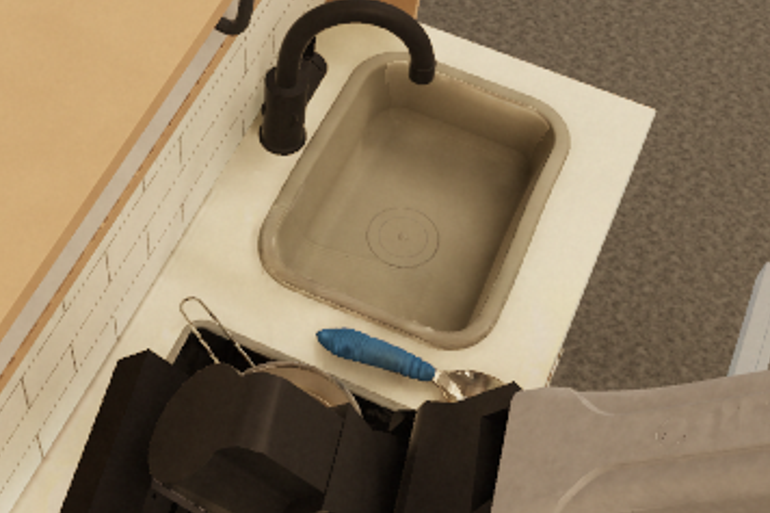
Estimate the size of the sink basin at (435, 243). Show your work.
Real size ~ 17.7 cm
Edges: (305, 149), (529, 242)
Apparent size = sqrt((529 - 305)**2 + (242 - 149)**2) = 243 px
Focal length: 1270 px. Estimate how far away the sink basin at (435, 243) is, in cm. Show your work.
Distance from the camera = focal length * real size / apparent size = 1270 * 17.7 / 243 = 92.5 cm
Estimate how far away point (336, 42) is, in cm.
100.4
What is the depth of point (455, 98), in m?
1.00
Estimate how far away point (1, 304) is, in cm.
38.0
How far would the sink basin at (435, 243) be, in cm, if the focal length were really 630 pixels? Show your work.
Distance from the camera = focal length * real size / apparent size = 630 * 17.7 / 243 = 45.9 cm
